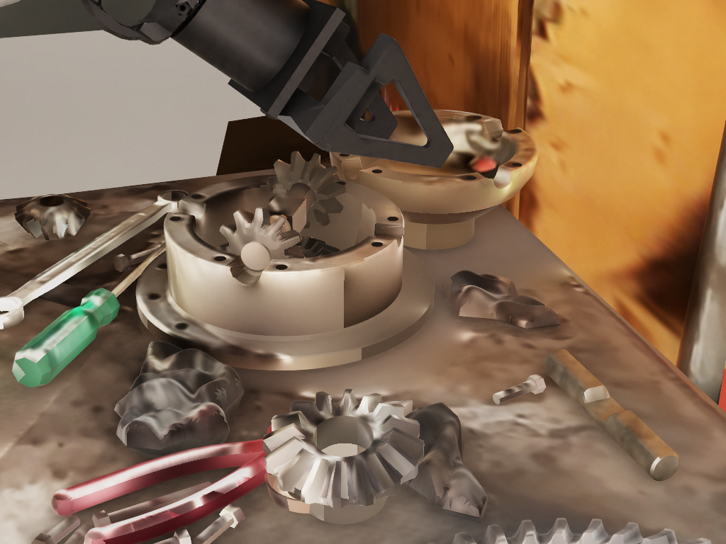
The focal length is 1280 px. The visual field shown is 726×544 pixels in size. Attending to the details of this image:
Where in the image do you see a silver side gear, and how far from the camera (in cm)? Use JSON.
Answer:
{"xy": [349, 447], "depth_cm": 72.9}

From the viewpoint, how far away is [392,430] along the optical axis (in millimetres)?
698

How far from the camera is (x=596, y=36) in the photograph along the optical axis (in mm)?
1197

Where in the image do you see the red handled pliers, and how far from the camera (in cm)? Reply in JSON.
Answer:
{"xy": [220, 491], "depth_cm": 70.7}

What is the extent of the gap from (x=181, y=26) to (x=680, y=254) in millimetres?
777

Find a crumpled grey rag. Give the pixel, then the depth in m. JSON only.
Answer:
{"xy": [205, 390], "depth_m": 0.784}

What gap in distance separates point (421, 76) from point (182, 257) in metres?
0.649

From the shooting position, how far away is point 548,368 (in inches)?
32.91

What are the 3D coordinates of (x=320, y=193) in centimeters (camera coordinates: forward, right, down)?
(92.7, -3.1, -5.7)

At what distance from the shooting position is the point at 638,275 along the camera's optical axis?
1.322 m

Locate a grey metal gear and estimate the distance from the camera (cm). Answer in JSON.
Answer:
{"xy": [313, 186], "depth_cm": 92.6}

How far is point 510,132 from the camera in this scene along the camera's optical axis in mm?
1040

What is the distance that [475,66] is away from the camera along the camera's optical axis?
4.237ft

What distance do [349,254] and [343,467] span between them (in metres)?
0.205

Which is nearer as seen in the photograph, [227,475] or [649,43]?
[227,475]

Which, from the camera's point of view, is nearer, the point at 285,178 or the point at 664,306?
the point at 285,178

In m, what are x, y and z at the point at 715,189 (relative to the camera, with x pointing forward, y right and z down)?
(1.202, 0.331, -0.078)

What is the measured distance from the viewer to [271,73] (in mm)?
684

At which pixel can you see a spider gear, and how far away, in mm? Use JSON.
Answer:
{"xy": [65, 217], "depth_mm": 1016}

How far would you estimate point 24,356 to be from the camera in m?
0.809

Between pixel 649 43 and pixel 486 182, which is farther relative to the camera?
pixel 649 43

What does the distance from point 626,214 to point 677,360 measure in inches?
6.15

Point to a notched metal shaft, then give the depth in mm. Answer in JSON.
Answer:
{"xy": [656, 467], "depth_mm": 736}
